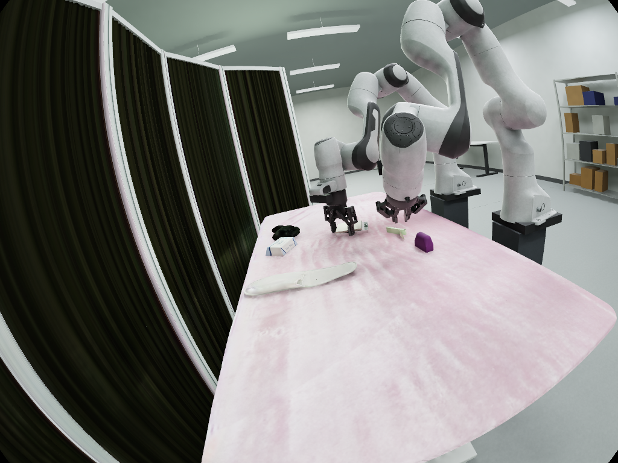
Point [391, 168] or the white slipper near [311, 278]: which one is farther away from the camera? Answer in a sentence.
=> Comparing the white slipper near [311, 278] and point [391, 168], the more distant object is the white slipper near [311, 278].
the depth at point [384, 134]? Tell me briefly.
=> Along the camera's viewing axis, point [384, 134] is 40.6 centimeters out.
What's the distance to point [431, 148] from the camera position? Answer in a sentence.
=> From the viewpoint of this photo, point [431, 148] is 45.8 centimeters away.
